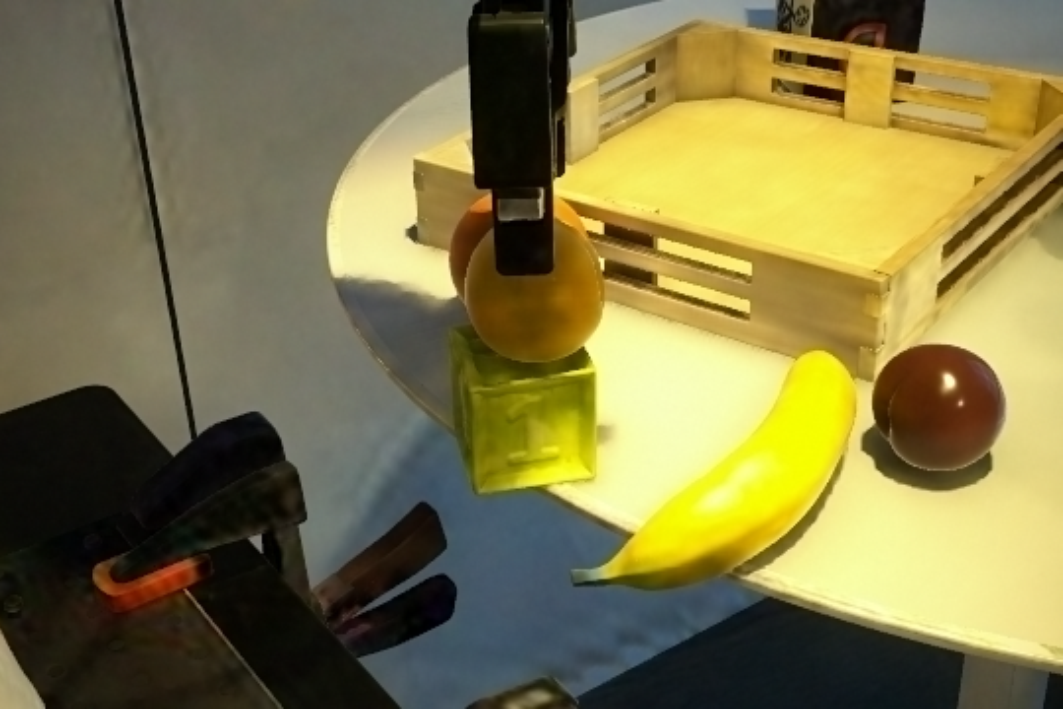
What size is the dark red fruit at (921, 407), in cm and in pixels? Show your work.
Physical size ≈ 5.2 cm
Opposite edges: (872, 407), (1005, 407)
Size in pixels = 1005 - 872 = 133 px
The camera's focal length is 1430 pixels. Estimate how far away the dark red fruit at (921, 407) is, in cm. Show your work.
Depth = focal length * physical size / size in pixels = 1430 * 5.2 / 133 = 55.9 cm
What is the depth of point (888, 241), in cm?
77.8
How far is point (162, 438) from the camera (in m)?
1.467
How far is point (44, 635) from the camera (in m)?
0.587
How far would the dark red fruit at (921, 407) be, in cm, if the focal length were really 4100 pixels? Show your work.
Depth = focal length * physical size / size in pixels = 4100 * 5.2 / 133 = 160.3 cm
